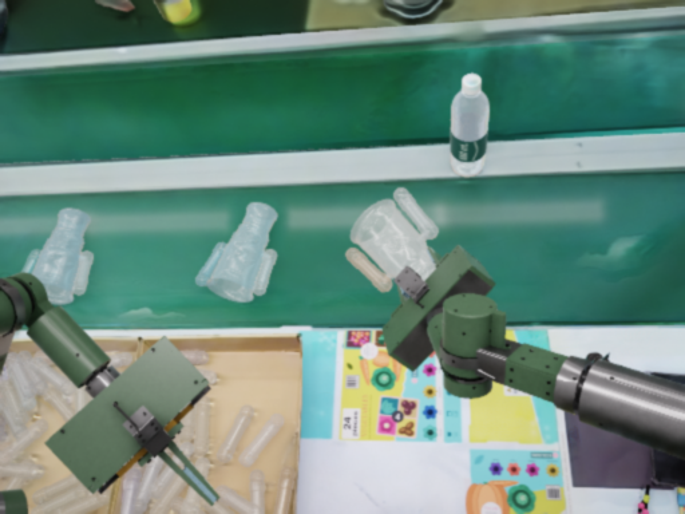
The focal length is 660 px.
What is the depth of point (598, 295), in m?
1.119
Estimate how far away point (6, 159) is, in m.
1.463
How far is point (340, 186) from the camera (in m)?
1.296
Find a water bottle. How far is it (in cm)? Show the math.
Position in the image: (466, 145)
Opposite edges: (450, 131), (487, 133)
Apparent span = √((487 − 450)² + (133 − 131)²) = 37 px
Actual span ≈ 6.4 cm
Depth = focal length × actual span ÷ apparent span = 660 × 6.4 ÷ 37 = 114.2 cm
